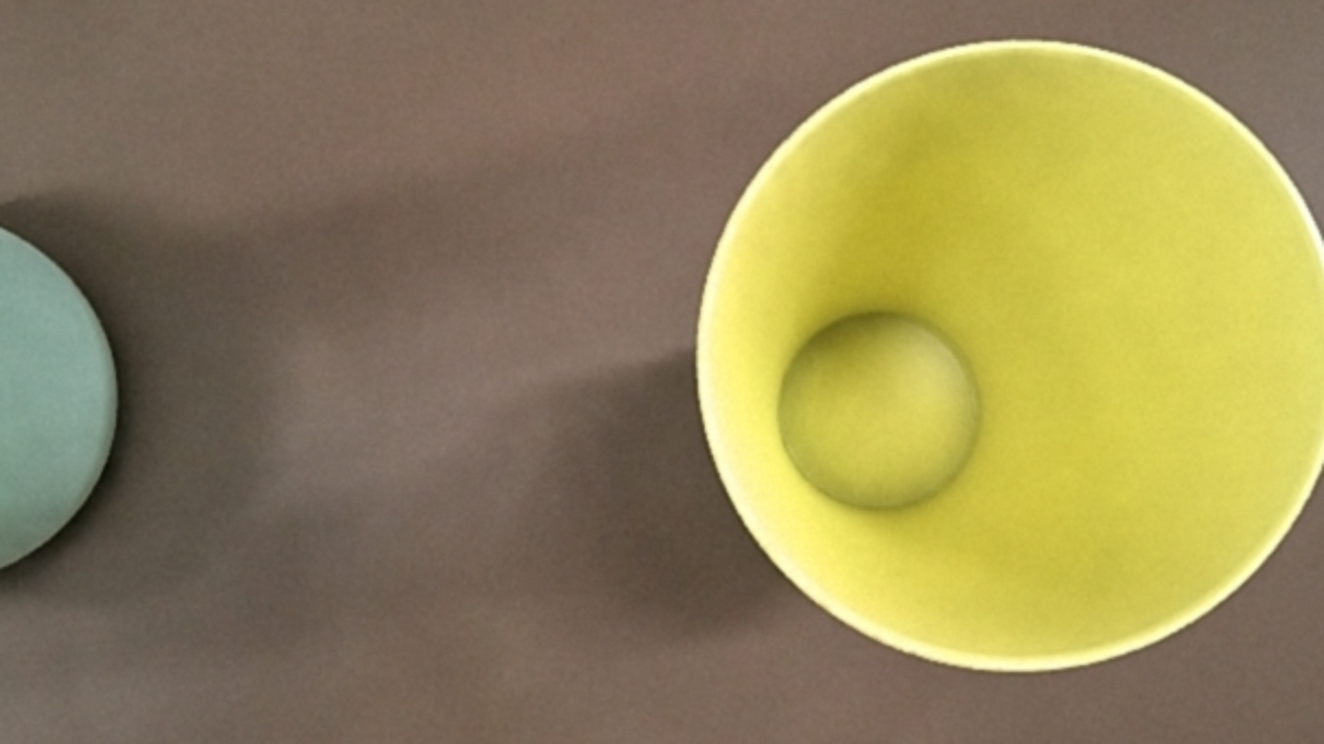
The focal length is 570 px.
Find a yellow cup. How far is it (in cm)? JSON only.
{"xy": [974, 447], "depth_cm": 14.6}
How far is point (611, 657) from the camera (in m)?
0.156
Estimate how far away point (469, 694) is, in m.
0.158
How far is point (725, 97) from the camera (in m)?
0.156
